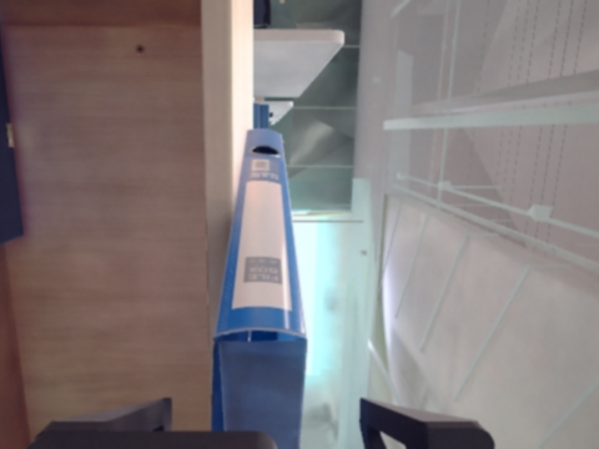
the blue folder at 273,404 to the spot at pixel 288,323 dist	4 cm
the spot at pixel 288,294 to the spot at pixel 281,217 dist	8 cm
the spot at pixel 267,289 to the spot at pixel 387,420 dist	7 cm
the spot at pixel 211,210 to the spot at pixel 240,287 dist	9 cm
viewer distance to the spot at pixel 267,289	18 cm
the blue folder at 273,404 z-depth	18 cm
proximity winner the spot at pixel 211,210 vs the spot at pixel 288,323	the spot at pixel 288,323
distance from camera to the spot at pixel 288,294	19 cm
